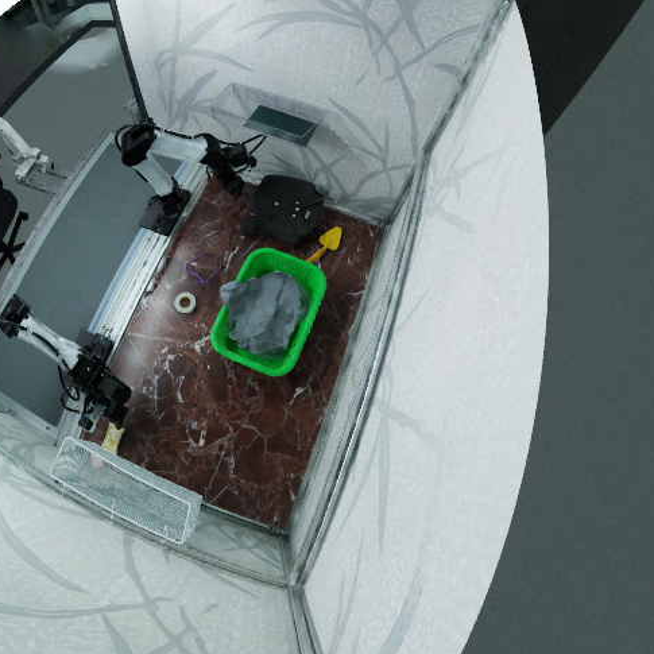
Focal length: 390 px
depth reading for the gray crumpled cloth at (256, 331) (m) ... 1.174
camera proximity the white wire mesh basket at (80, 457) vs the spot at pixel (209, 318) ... white wire mesh basket at (80, 457)
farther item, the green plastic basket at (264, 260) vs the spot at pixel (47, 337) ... green plastic basket at (264, 260)
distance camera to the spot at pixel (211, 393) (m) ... 1.144
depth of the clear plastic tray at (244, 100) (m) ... 1.073
